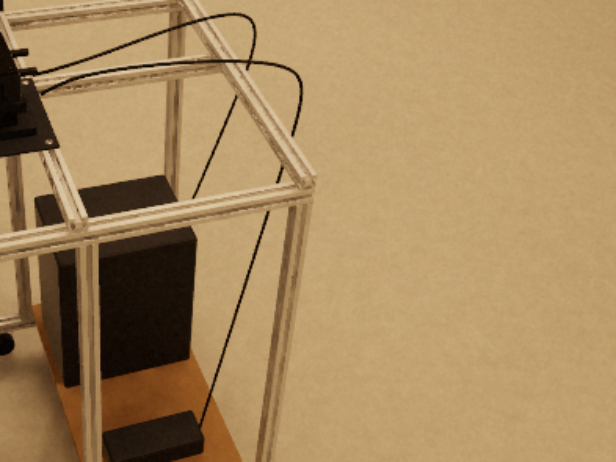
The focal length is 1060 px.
**how far is pixel (402, 364) from pixel (28, 293) in real life
(Unit: feet)**
2.1 ft

**whether pixel (28, 293) is farther from the viewer than pixel (560, 273)
(yes/no)**
No

**Which is nearest the camera out of pixel (112, 335) and pixel (602, 328)?**
Pixel (112, 335)

